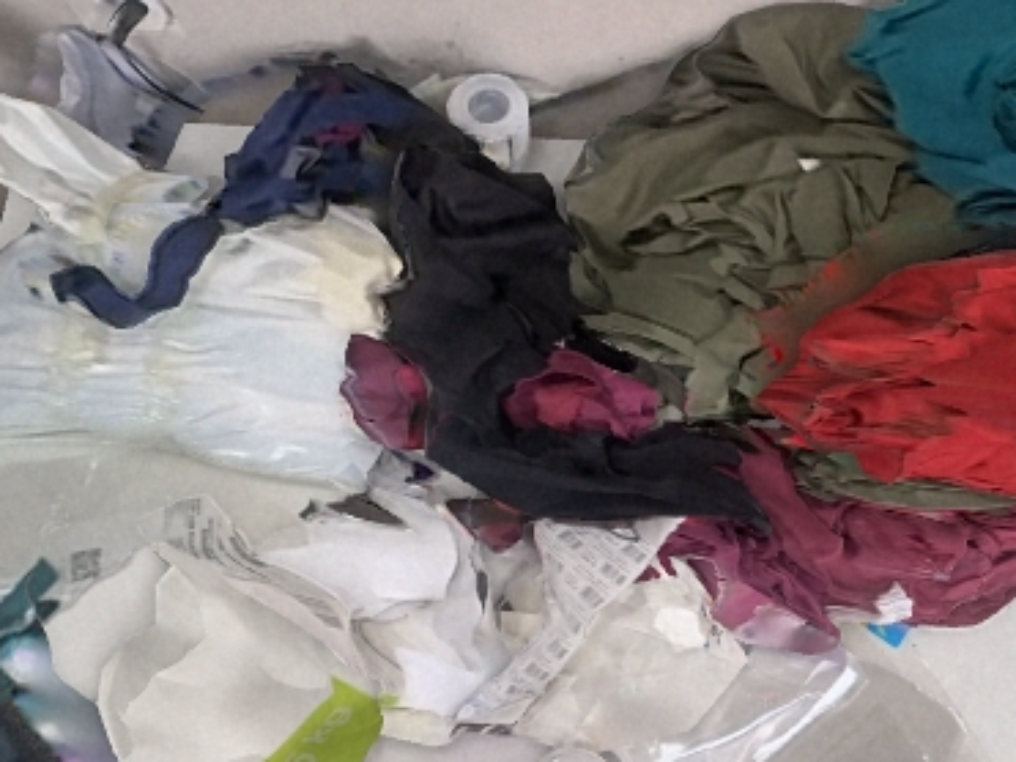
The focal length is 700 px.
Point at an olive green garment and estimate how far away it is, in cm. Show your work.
Pixel: (754, 239)
Endpoints: (597, 338), (917, 90)
Size in the image = √((917 - 597)² + (338 - 90)²) = 405 px
Real size ≈ 34.5 cm
Distance from the camera = focal length × real size / size in the image = 700 × 34.5 / 405 = 59.6 cm
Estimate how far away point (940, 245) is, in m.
0.61
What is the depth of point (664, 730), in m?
0.63
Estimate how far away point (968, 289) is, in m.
0.54
